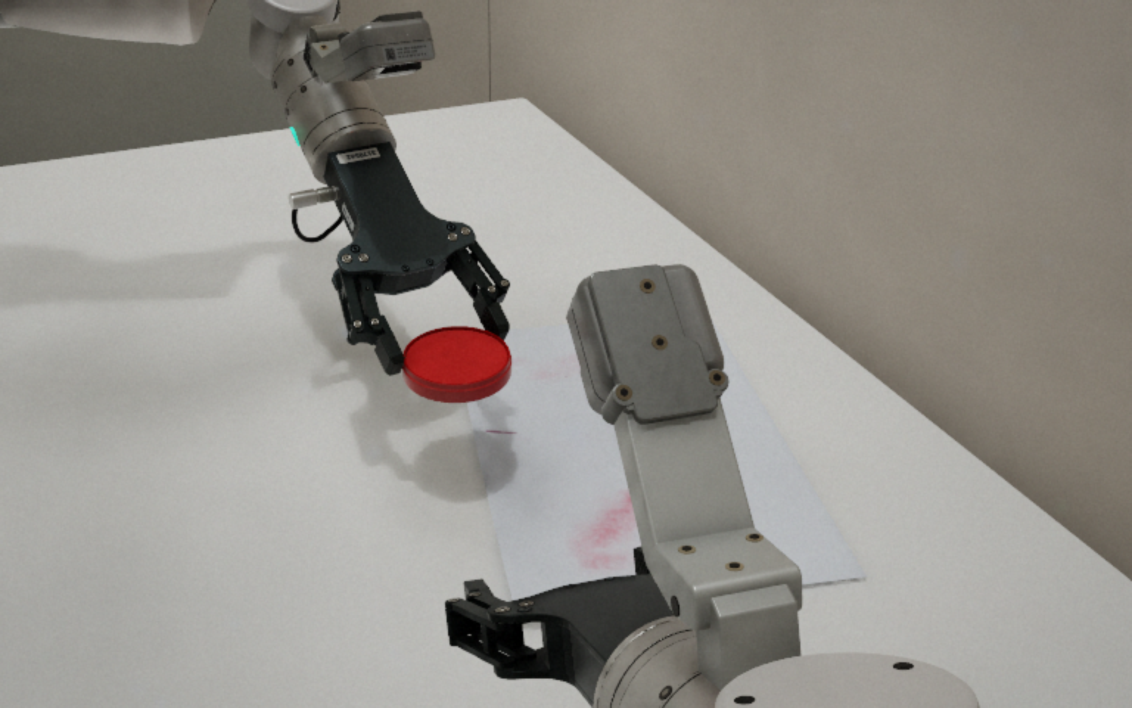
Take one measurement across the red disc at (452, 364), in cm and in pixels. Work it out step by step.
True span ≈ 6.3 cm
Edge pixels: (403, 364), (511, 364)
Span in the image = 511 - 403 = 108 px
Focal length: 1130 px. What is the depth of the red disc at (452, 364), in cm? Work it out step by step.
Depth = focal length * true span / span in the image = 1130 * 6.3 / 108 = 65.9 cm
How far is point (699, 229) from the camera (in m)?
1.025
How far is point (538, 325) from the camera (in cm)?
86.8
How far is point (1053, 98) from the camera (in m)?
0.641
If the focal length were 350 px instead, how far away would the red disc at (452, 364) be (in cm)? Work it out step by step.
Depth = focal length * true span / span in the image = 350 * 6.3 / 108 = 20.4 cm
